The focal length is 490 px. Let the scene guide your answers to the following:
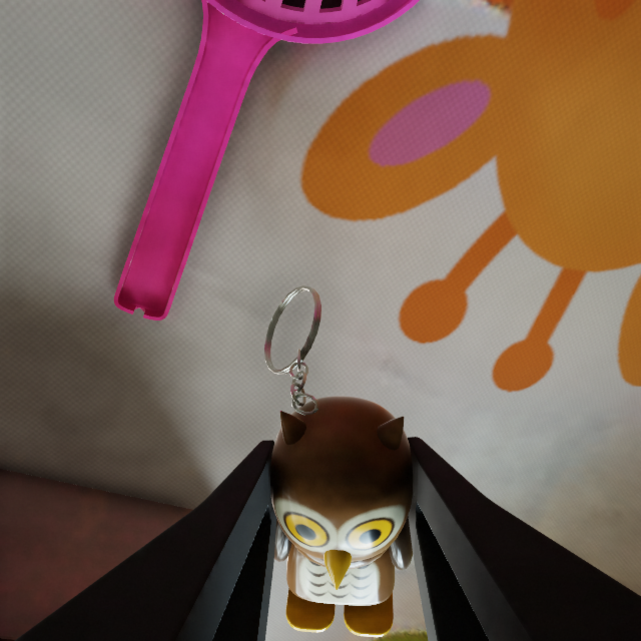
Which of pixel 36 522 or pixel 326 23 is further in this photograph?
pixel 36 522

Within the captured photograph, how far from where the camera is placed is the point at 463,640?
0.283 ft

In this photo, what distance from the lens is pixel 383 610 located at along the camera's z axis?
5.02 inches

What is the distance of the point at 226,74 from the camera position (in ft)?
0.404

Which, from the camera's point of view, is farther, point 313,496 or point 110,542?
point 110,542

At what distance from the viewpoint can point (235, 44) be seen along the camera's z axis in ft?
0.394

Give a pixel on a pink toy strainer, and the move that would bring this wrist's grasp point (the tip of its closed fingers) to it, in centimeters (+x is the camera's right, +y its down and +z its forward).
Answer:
[170, 211], offset (-4.7, -6.3, 2.1)

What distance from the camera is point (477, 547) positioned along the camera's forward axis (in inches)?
2.50

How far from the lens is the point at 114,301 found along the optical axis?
0.144 metres

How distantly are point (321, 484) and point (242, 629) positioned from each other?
2.9 cm

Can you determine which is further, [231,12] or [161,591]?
[231,12]

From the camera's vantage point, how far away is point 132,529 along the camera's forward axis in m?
0.176

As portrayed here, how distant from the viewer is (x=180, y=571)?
60 millimetres

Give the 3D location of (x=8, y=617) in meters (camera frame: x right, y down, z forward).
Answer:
(-0.086, 0.082, 0.135)

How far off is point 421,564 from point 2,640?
0.118 m

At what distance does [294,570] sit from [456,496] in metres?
0.058

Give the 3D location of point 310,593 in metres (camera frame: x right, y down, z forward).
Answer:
(-0.002, 0.067, 0.120)
